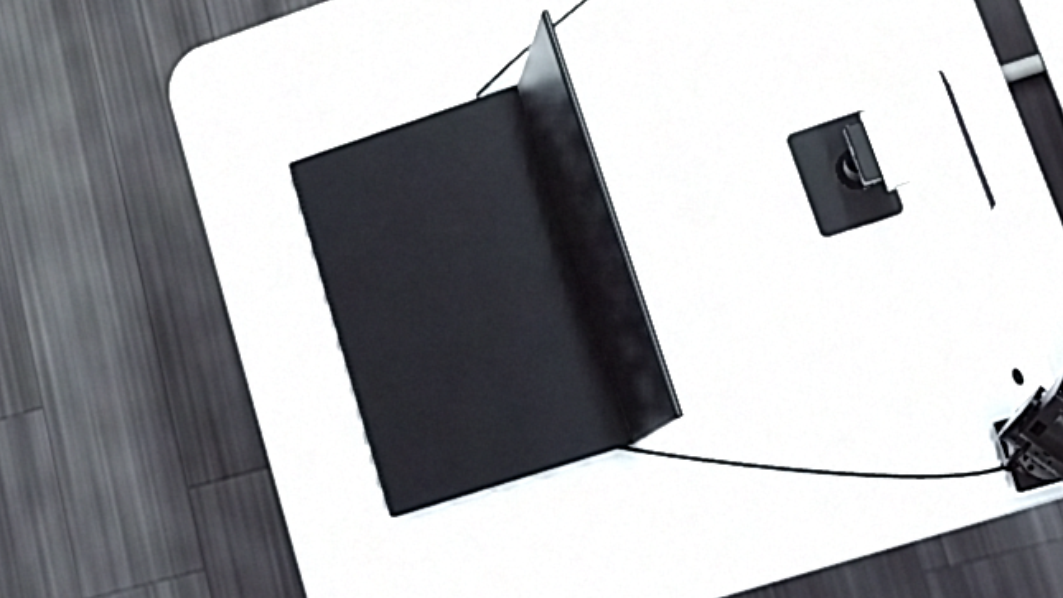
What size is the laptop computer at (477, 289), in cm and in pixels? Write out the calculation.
Physical span ~ 37.9 cm
Endpoints: (420, 117), (539, 474)
Span in pixels = sqrt((539 - 420)**2 + (474 - 117)**2) = 376 px
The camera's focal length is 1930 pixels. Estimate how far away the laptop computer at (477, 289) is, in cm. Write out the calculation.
Distance from the camera = focal length * physical span / span in pixels = 1930 * 37.9 / 376 = 194.5 cm
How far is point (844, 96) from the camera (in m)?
1.912
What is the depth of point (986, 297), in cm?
184.5
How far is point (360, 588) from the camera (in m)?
1.934
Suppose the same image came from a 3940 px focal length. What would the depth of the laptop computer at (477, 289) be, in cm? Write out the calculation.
Distance from the camera = focal length * physical span / span in pixels = 3940 * 37.9 / 376 = 397.1 cm
